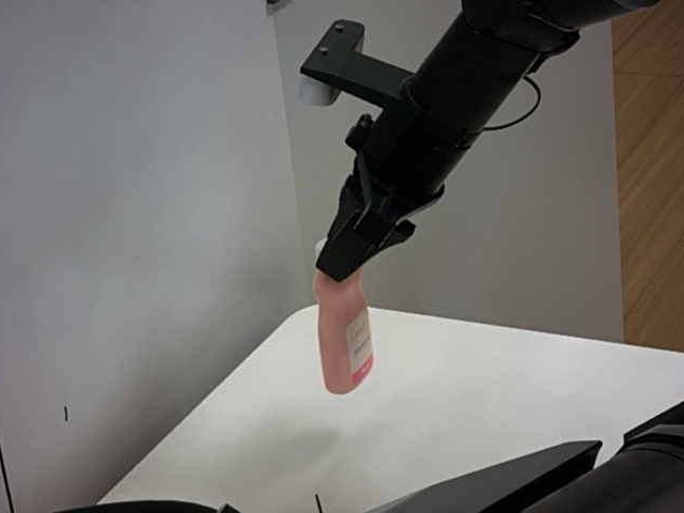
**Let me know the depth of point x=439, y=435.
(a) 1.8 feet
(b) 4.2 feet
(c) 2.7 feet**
b

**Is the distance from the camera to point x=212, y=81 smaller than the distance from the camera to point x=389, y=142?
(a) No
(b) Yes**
a

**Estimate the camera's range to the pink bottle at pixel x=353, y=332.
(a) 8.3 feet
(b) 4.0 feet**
b

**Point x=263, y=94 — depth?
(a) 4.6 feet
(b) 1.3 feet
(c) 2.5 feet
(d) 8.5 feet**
a

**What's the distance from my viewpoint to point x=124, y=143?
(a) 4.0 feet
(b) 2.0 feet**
a

